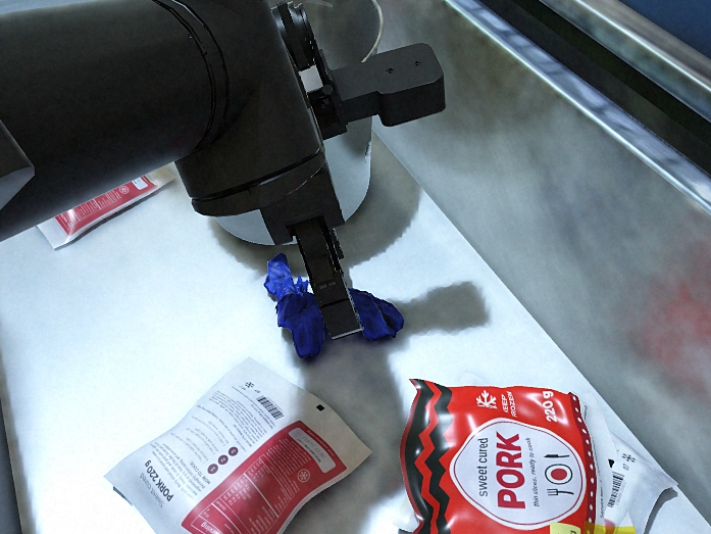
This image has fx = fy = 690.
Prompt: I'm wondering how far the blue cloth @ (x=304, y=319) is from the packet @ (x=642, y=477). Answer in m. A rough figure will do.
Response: Roughly 0.30 meters.

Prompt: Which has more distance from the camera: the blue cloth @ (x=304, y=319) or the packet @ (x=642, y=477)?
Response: I think the blue cloth.

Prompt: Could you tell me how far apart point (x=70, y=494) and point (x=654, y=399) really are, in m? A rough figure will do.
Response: I get 0.46 meters.

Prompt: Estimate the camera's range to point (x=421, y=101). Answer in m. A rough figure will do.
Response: Depth: 0.47 meters.

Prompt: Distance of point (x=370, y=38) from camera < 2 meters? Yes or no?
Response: Yes.

